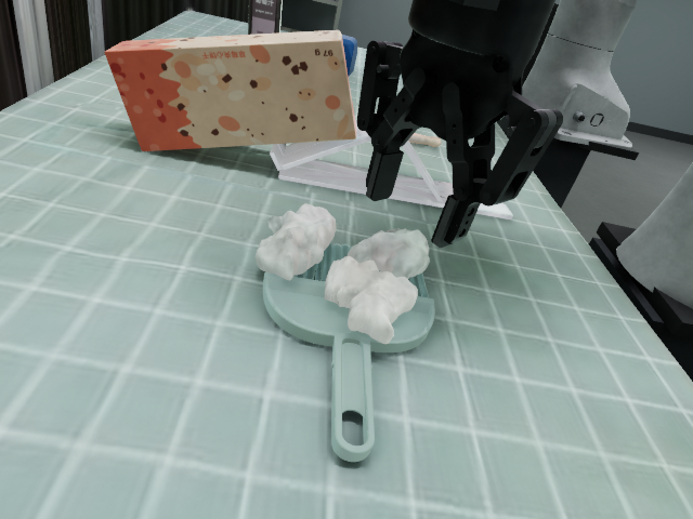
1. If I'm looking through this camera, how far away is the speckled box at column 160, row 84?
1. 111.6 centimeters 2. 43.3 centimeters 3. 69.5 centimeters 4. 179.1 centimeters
2. 43.3 centimeters
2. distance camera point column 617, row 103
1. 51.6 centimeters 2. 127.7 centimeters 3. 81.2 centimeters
3. 81.2 centimeters
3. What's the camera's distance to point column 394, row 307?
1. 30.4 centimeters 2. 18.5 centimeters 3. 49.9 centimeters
1. 30.4 centimeters
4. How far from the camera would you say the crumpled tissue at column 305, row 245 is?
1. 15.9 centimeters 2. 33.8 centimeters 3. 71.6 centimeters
2. 33.8 centimeters
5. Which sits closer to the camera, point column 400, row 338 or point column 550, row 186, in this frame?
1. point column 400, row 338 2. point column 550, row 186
1. point column 400, row 338
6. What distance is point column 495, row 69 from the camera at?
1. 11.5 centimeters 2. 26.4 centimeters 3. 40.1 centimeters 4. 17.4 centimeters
2. 26.4 centimeters
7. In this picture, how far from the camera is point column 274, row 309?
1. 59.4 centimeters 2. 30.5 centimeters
2. 30.5 centimeters
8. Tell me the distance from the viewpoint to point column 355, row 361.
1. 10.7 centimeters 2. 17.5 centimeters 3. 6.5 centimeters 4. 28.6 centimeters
4. 28.6 centimeters
